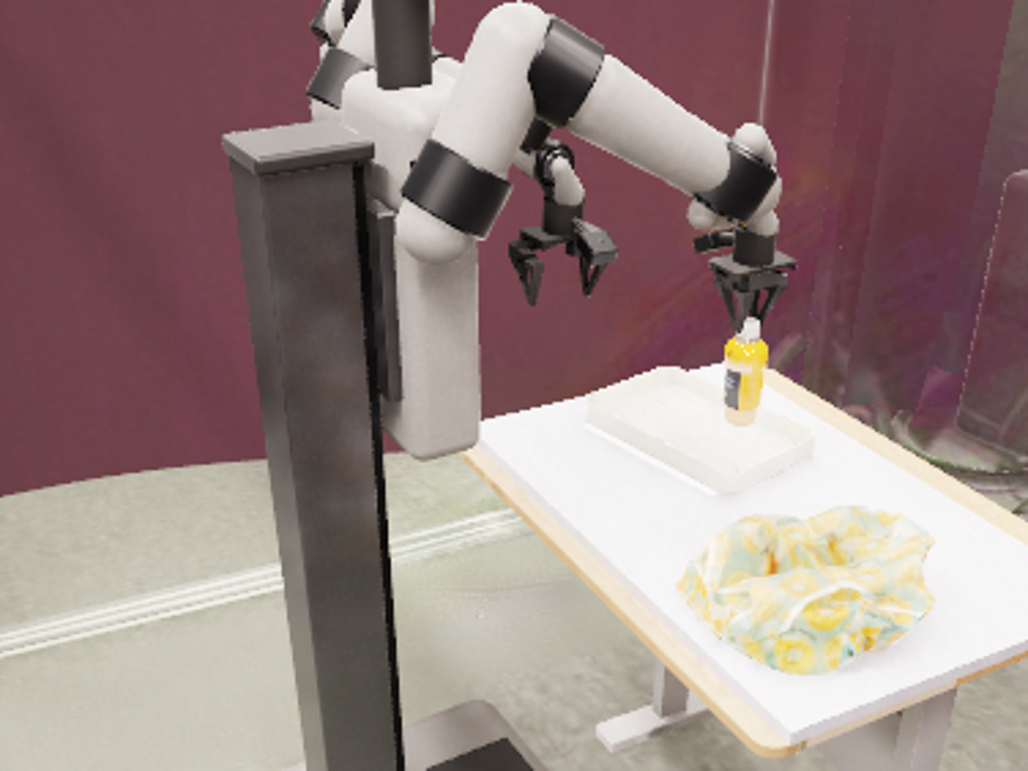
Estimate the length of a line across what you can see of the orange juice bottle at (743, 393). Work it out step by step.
Actual size ~ 12.9 cm
Edge pixels: (742, 426), (747, 339)
Size in the image = sqrt((747 - 742)**2 + (426 - 339)**2) = 87 px
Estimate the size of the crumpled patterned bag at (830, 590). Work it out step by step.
Actual size ~ 29.3 cm
Edge pixels: (678, 590), (931, 590)
Size in the image = 931 - 678 = 253 px
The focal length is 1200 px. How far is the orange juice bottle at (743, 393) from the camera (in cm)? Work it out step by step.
Depth = focal length * actual size / size in the image = 1200 * 12.9 / 87 = 177.9 cm
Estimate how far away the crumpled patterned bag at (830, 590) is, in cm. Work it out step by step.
Depth = focal length * actual size / size in the image = 1200 * 29.3 / 253 = 139.0 cm
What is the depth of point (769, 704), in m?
1.318
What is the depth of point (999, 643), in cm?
140.5
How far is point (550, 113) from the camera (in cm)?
114.5
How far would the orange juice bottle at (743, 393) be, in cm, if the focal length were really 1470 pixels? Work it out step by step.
Depth = focal length * actual size / size in the image = 1470 * 12.9 / 87 = 218.0 cm
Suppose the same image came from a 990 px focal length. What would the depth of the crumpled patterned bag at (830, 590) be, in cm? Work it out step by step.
Depth = focal length * actual size / size in the image = 990 * 29.3 / 253 = 114.7 cm
